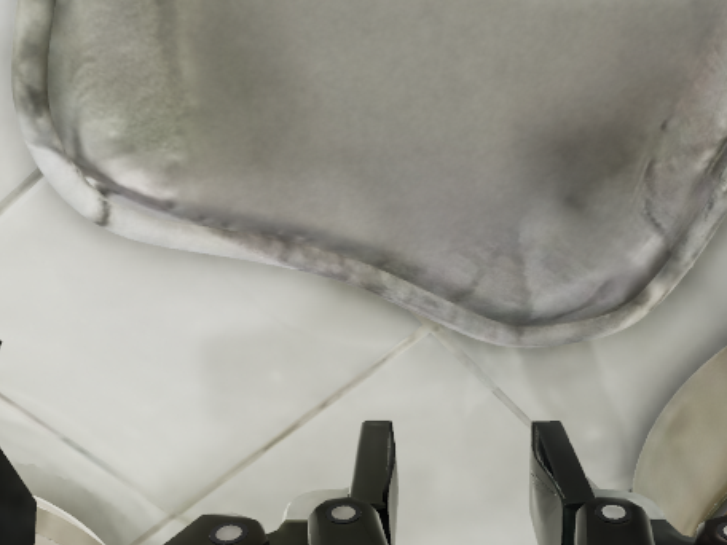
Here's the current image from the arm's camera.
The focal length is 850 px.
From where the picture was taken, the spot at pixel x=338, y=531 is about 5 inches away.
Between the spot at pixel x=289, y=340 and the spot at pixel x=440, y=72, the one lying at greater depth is the spot at pixel x=289, y=340.
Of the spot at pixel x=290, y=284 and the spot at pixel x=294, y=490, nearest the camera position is the spot at pixel x=290, y=284.
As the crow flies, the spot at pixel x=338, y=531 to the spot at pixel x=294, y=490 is 6 inches.
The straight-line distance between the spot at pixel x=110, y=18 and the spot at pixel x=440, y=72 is 3 inches.
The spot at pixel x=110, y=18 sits 8 inches from the camera.
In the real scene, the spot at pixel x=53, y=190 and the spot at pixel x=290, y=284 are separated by 3 inches, point to point.
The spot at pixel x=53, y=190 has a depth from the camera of 9 inches.
